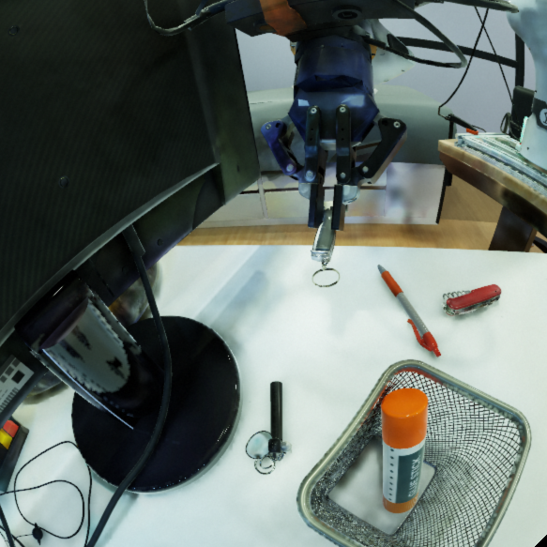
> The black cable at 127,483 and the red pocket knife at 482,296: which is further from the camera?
the red pocket knife
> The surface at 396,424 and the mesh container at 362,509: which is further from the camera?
the mesh container at 362,509
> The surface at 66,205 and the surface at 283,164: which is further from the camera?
the surface at 283,164
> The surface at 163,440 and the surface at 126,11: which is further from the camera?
the surface at 163,440
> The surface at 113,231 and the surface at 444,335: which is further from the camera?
the surface at 444,335
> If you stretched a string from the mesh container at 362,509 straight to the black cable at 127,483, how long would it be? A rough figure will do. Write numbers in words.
nineteen centimetres
